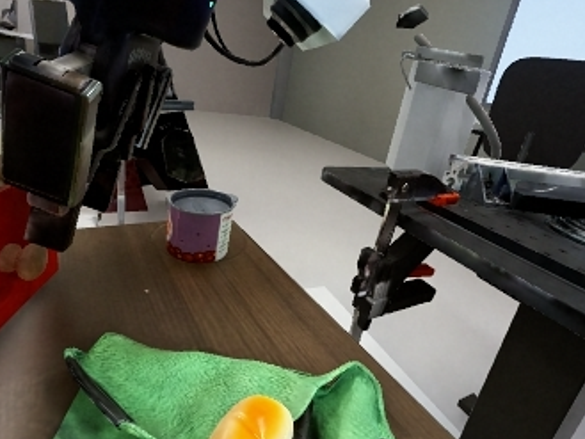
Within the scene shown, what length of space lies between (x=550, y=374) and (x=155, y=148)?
1.75 metres

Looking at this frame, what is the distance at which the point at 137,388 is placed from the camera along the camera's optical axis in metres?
0.21

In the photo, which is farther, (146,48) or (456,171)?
(456,171)

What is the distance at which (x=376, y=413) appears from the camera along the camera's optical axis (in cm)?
22.4

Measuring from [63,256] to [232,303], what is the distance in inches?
6.25

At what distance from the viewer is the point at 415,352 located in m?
1.41

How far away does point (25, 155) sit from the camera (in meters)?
0.14

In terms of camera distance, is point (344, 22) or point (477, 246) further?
point (477, 246)

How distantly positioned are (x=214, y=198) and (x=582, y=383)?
381 millimetres

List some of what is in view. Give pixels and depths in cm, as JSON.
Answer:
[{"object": "tin can", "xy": [191, 231], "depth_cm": 33.8}]

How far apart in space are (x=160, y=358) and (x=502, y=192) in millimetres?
411

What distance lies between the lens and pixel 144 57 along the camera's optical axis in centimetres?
19.6

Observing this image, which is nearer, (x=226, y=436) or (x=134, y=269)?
(x=226, y=436)

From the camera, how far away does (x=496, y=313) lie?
5.822 feet

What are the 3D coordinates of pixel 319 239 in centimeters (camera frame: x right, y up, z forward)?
(15.2, -10.1, 217.6)

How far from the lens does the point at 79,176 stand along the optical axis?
6.07 inches

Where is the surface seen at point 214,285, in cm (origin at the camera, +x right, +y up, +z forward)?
(-7.0, -5.6, 32.7)

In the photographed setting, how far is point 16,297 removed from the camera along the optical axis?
240 millimetres
